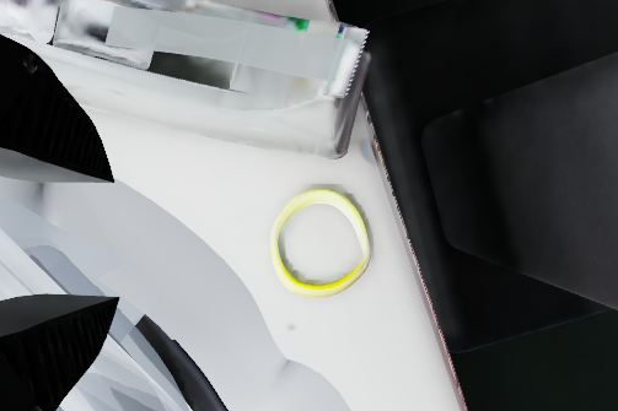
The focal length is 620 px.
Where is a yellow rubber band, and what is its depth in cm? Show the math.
Pixel: (360, 268)
Endpoints: (305, 190), (331, 295)
Span in pixels = √((331 - 305)² + (295 - 190)²) = 108 px
True span ≈ 6.5 cm
Distance = focal length × true span / span in pixels = 620 × 6.5 / 108 = 37.3 cm
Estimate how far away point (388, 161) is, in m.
0.835
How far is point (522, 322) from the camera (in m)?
0.854
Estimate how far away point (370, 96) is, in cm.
82.6
